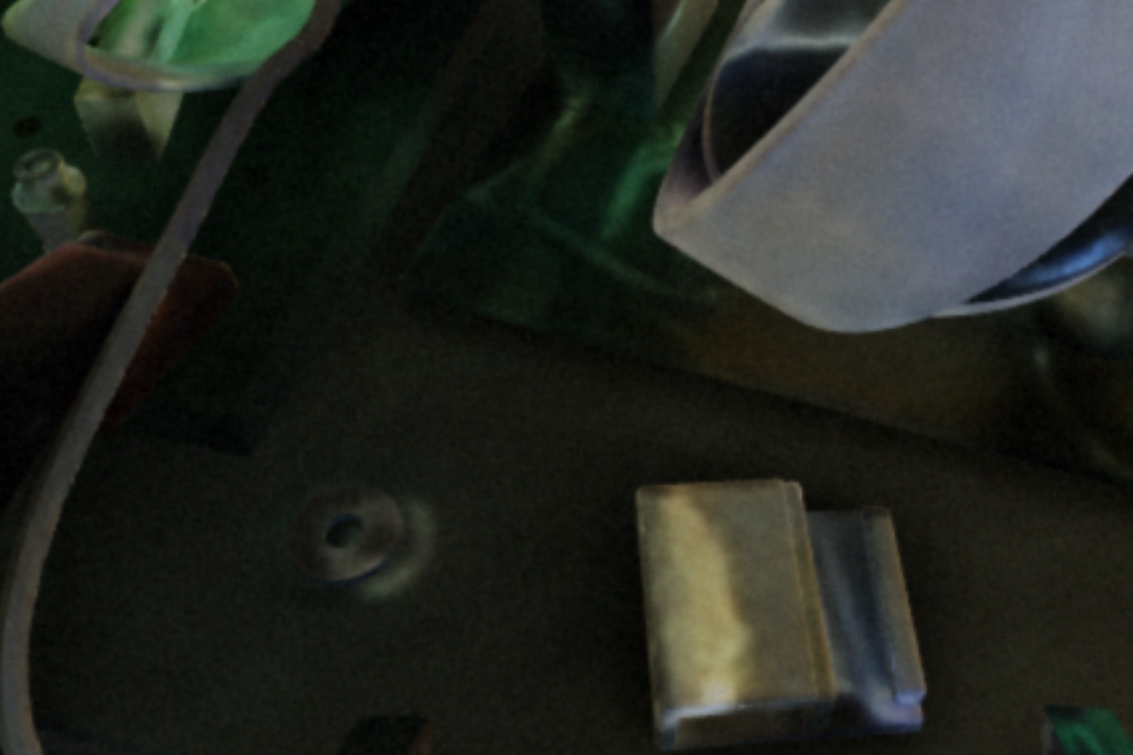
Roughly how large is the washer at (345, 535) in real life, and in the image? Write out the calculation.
Actual span ≈ 1.9 cm
Opposite edges: (286, 535), (402, 535)
Span in pixels = 402 - 286 = 116 px
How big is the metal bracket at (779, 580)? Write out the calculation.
Actual span ≈ 4.2 cm
Opposite edges: (772, 479), (791, 741)
Span in pixels = √((791 - 772)² + (741 - 479)²) = 263 px
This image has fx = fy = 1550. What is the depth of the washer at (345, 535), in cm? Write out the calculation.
Depth = focal length · actual span / span in pixels = 1550 · 1.9 / 116 = 25.4 cm
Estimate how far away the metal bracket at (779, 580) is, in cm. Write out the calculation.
Depth = focal length · actual span / span in pixels = 1550 · 4.2 / 263 = 24.8 cm
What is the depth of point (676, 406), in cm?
28.7
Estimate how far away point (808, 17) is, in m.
0.226
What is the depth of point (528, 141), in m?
0.328
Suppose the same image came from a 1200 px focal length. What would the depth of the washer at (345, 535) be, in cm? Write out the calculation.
Depth = focal length · actual span / span in pixels = 1200 · 1.9 / 116 = 19.7 cm
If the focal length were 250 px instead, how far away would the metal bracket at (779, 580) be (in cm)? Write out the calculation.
Depth = focal length · actual span / span in pixels = 250 · 4.2 / 263 = 4.0 cm
